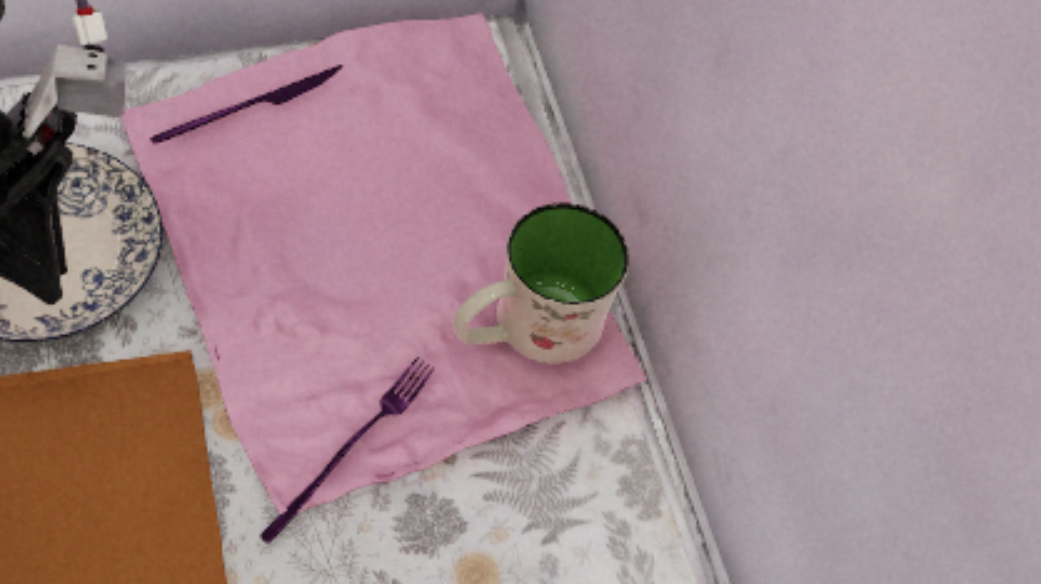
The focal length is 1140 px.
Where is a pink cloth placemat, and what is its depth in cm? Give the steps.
Pixel: (290, 318)
Opposite edges: (197, 317), (563, 185)
Span in the image = √((563 − 197)² + (317 − 185)²) = 389 px
Actual span ≈ 37.9 cm
Depth = focal length × actual span / span in the image = 1140 × 37.9 / 389 = 111.1 cm
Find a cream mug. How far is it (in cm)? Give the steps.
Pixel: (565, 280)
Opposite edges: (513, 346), (601, 214)
Span in the image = √((601 − 513)² + (346 − 214)²) = 159 px
Actual span ≈ 13.8 cm
Depth = focal length × actual span / span in the image = 1140 × 13.8 / 159 = 98.9 cm
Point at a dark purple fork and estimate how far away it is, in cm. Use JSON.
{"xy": [393, 408], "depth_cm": 100.3}
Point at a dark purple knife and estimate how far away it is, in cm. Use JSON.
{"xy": [278, 96], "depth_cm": 114.2}
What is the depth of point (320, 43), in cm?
117.5
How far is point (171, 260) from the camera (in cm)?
105.8
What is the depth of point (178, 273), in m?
1.052
